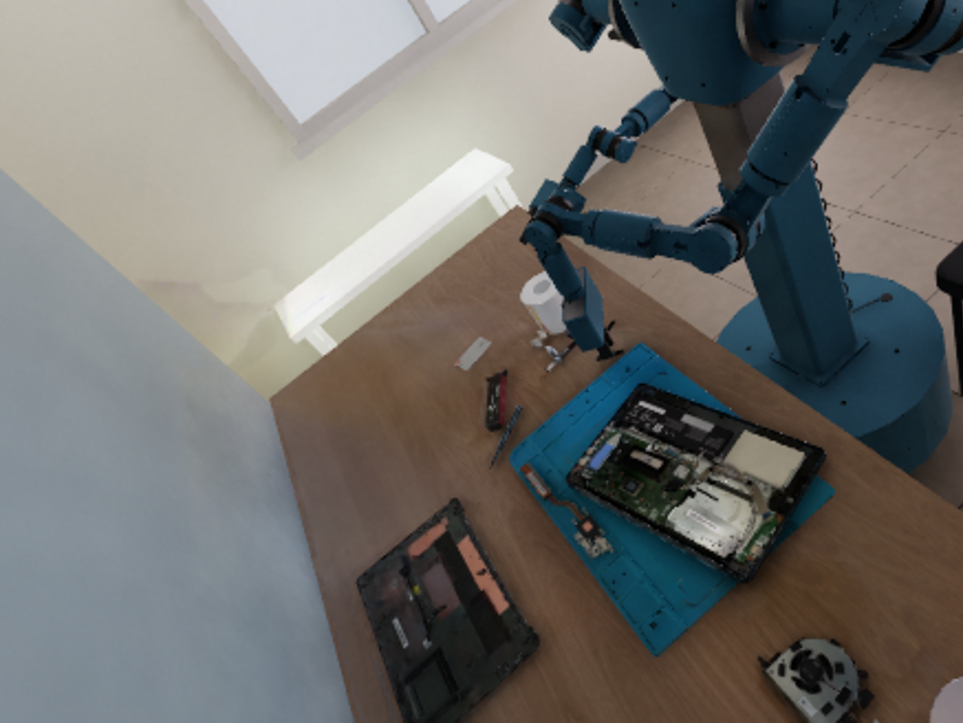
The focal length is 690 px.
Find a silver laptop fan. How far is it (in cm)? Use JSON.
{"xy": [818, 691], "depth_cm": 82.8}
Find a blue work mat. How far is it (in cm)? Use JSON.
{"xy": [666, 572], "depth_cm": 101.7}
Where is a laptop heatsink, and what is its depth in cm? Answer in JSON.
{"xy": [596, 536], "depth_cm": 110.6}
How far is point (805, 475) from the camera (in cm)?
101.1
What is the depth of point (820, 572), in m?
0.922
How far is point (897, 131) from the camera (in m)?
2.621
